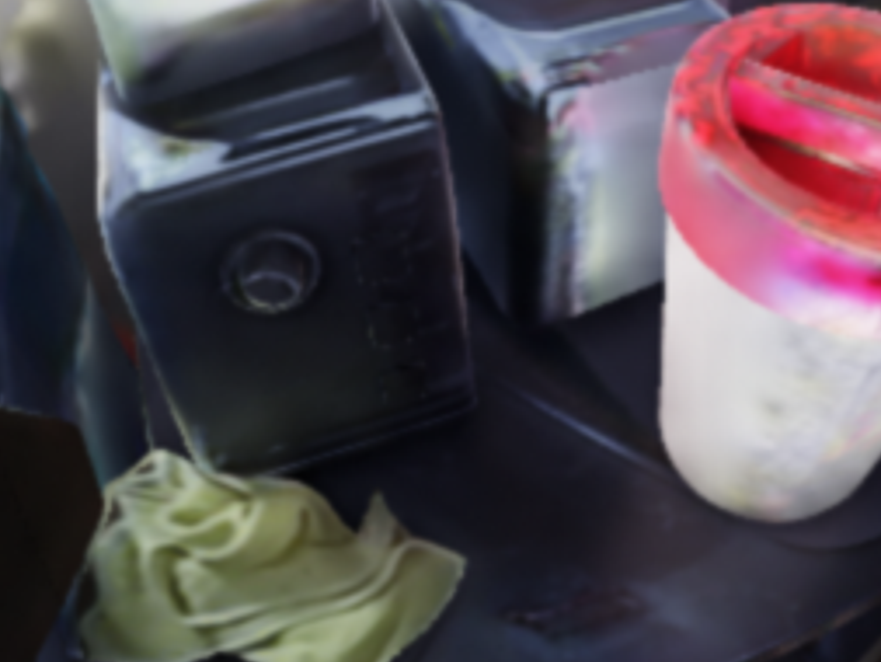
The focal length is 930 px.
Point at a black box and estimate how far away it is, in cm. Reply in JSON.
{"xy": [294, 217], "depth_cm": 40.9}
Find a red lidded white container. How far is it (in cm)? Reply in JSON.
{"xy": [788, 444], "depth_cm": 40.7}
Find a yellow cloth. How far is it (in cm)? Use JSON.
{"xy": [283, 548], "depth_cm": 43.3}
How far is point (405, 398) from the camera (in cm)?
49.2
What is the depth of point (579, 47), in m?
0.489
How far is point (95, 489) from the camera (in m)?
0.089
